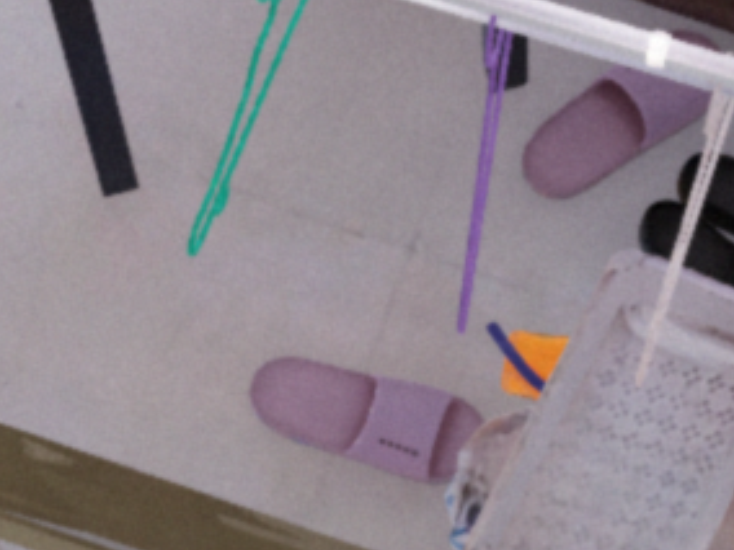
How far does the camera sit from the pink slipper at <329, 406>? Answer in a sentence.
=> Along the camera's viewing axis, the pink slipper at <329, 406> is 5.35 meters out.
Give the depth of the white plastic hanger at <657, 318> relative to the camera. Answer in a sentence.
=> Relative to the camera, the white plastic hanger at <657, 318> sits at a depth of 3.96 meters.
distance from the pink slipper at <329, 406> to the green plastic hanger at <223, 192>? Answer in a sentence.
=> The straight-line distance between the pink slipper at <329, 406> and the green plastic hanger at <223, 192> is 1.29 meters.
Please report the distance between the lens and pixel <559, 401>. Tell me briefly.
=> The depth at pixel <559, 401> is 4.33 meters.
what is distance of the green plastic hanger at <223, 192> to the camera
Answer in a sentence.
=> In camera coordinates, the green plastic hanger at <223, 192> has a depth of 4.08 meters.
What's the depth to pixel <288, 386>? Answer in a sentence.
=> From the viewpoint of this photo, pixel <288, 386> is 5.36 meters away.
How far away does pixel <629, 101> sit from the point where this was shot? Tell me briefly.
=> In camera coordinates, pixel <629, 101> has a depth of 5.45 meters.
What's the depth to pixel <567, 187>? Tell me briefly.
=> The image puts pixel <567, 187> at a depth of 5.42 meters.
